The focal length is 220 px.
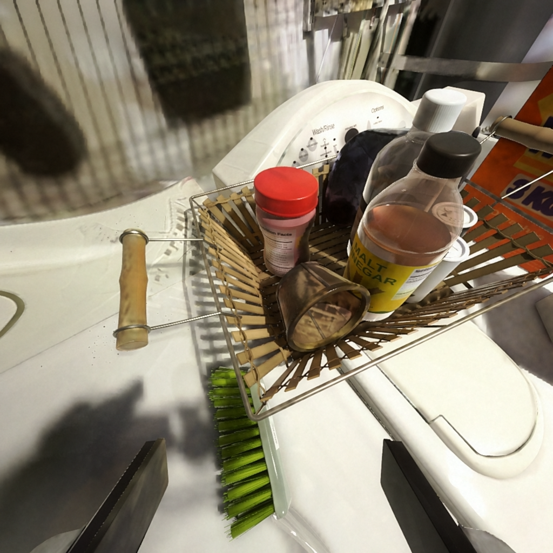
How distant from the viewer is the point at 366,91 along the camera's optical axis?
1.170 feet

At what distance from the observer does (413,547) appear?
0.065 m

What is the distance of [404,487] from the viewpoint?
0.069 meters

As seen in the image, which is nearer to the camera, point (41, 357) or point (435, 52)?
point (41, 357)

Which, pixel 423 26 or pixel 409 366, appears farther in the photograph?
pixel 423 26

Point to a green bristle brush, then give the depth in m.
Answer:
[250,490], 0.181 m

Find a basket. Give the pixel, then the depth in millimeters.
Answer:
[137,339], 145 millimeters

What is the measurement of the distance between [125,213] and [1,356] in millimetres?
228

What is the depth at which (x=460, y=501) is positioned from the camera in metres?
0.187

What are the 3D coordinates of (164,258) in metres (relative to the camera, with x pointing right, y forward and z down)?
(-0.162, 0.312, -0.025)

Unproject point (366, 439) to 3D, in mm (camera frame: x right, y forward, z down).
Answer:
(91, 218, 164)

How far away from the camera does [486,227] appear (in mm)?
247

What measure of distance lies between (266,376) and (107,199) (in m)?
0.560

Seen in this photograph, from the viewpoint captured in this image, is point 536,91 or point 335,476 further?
point 536,91

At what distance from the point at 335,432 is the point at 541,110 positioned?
0.409m

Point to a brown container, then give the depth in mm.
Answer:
[321,296], 183 mm

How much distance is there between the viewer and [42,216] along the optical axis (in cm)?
46.5

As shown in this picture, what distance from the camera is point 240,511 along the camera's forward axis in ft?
0.567

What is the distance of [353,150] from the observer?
0.310 m

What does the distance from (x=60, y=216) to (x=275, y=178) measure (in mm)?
551

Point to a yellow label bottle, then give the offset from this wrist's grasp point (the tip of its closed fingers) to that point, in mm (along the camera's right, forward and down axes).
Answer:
[408, 253], offset (97, 58, -88)
